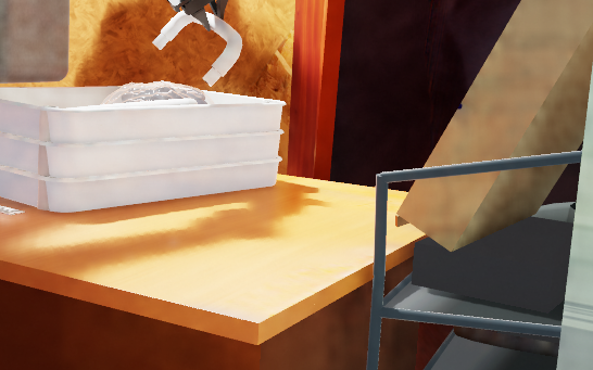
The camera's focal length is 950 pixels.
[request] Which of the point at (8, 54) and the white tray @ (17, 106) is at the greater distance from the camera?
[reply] point at (8, 54)
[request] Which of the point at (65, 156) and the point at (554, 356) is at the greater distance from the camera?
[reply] point at (554, 356)
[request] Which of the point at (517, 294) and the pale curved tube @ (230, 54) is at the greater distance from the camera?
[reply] pale curved tube @ (230, 54)
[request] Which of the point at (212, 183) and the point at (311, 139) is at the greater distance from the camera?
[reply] point at (311, 139)
